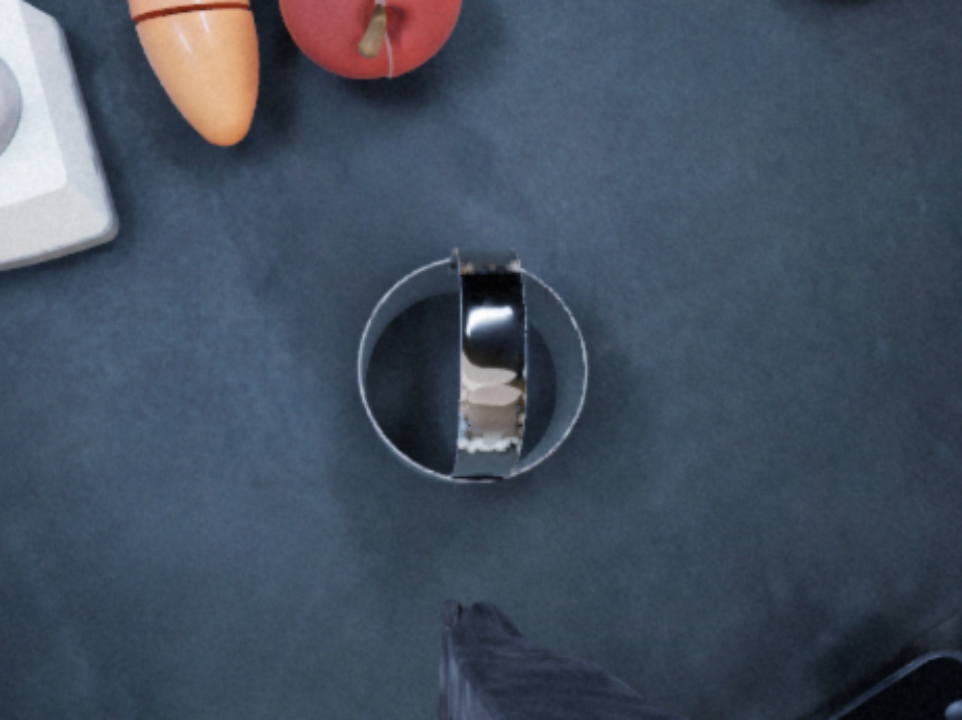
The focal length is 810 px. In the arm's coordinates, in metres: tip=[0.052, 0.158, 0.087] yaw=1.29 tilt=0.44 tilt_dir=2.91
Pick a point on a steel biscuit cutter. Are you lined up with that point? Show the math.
Steel biscuit cutter: pixel (482, 433)
Going straight down, the gripper lands at: (338, 545)
Offset right in the picture ≈ 0.033 m
Offset up in the picture ≈ 0.024 m
Picture right, in the arm's axes = (cos(yaw), sin(yaw)) = (cos(1.29), sin(1.29)) = (0.277, 0.961)
Picture up, in the arm's axes = (-sin(yaw), cos(yaw)) = (-0.961, 0.277)
Move = offset right · picture right + offset up · picture up = 0.033 · (0.277, 0.961) + 0.024 · (-0.961, 0.277) = (-0.014, 0.038) m
Target = tip + move = (0.052, 0.158) + (-0.014, 0.038) = (0.038, 0.196) m
Distance to move = √((-0.014)² + 0.038²) = 0.040 m
Lined up (within 0.02 m)? 0.040 ≥ 0.02, so no
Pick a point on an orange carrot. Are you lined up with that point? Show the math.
Orange carrot: pixel (209, 21)
Going straight down, the gripper lands at: (338, 545)
Offset right in the picture ≈ -0.035 m
Offset up in the picture ≈ 0.140 m
Picture right, in the arm's axes = (cos(yaw), sin(yaw)) = (cos(1.29), sin(1.29)) = (0.277, 0.961)
Picture up, in the arm's axes = (-sin(yaw), cos(yaw)) = (-0.961, 0.277)
Move = offset right · picture right + offset up · picture up = -0.035 · (0.277, 0.961) + 0.140 · (-0.961, 0.277) = (-0.144, 0.005) m
Target = tip + move = (0.052, 0.158) + (-0.144, 0.005) = (-0.092, 0.163) m
Distance to move = √((-0.144)² + 0.005²) = 0.144 m
Lined up (within 0.02 m)? 0.144 ≥ 0.02, so no
